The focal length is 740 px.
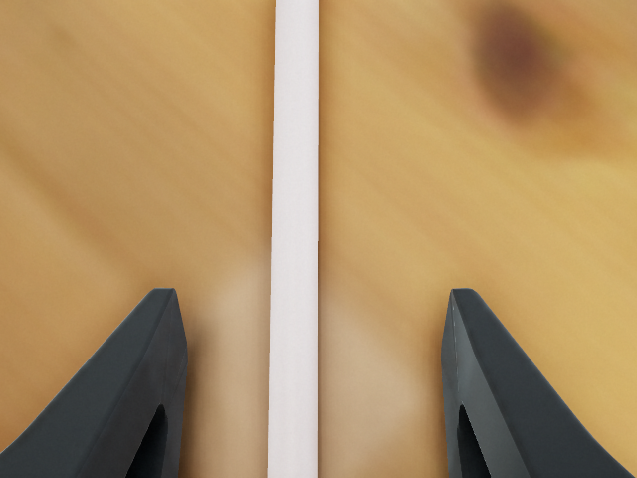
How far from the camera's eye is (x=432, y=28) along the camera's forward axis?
0.127 metres

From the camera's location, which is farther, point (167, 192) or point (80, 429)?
point (167, 192)

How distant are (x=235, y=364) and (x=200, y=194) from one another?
0.028 meters

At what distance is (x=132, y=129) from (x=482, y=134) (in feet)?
0.191

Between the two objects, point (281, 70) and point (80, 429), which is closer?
point (80, 429)

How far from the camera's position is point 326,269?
118 millimetres

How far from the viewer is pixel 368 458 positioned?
0.111 metres

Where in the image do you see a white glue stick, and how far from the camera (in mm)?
(293,90), 117 mm

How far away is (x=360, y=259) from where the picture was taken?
11.8 cm

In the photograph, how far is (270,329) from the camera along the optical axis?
0.366ft

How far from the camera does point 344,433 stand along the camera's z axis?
4.41 inches

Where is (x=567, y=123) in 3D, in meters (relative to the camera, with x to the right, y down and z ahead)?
(0.042, -0.019, 0.123)

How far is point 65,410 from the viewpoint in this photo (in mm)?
71

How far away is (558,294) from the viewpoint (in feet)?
0.381

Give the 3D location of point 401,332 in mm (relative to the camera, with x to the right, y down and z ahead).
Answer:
(13, 15, 115)

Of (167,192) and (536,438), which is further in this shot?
(167,192)

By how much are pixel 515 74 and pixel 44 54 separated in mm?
80

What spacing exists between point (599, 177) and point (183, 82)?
0.071 m
